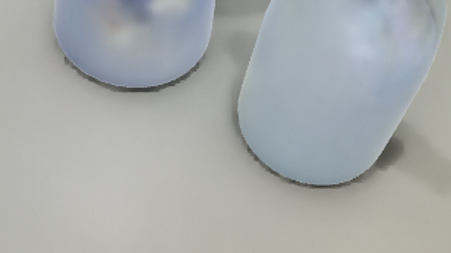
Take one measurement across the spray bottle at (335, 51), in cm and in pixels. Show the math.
True size ~ 6.5 cm
Opposite edges: (262, 22), (420, 86)
Apparent size = sqrt((420 - 262)**2 + (86 - 22)**2) = 170 px
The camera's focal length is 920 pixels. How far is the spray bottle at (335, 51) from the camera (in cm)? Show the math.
Distance = focal length * true size / apparent size = 920 * 6.5 / 170 = 35.2 cm
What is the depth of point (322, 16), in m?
0.33
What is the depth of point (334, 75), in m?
0.34
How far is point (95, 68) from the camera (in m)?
0.41
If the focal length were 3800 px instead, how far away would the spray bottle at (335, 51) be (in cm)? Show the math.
Distance = focal length * true size / apparent size = 3800 * 6.5 / 170 = 145.3 cm
